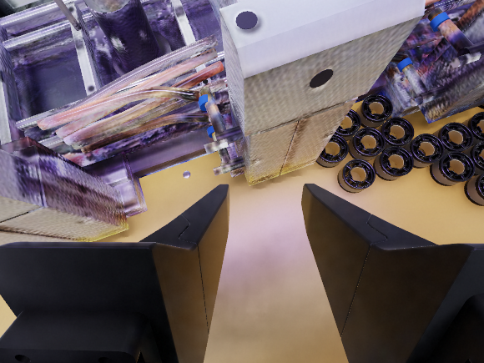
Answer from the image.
What's the hand-relative offset to point column 415, row 37? Use cm. A rough figure will do.

right by 15, up by 6, forward by 20

If the hand keeps moving straight where it points, how far until the fingertips are level with point column 68, row 178? Use cm. A rough figure will do. Number only.

3

How far are the pincers' tips from point column 417, row 120? Use cm. A rough figure will do. Number only.

21

how far left or right do the fingers have to go to be in line with point column 68, row 178
Use cm. A rough figure will do.

left by 11

